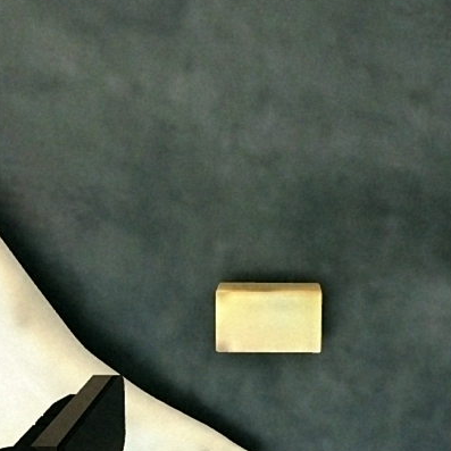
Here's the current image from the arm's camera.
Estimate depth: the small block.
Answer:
Approx. 20.9 centimeters.
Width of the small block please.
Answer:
Approx. 2.7 centimeters.
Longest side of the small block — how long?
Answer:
Approx. 4.1 centimeters.
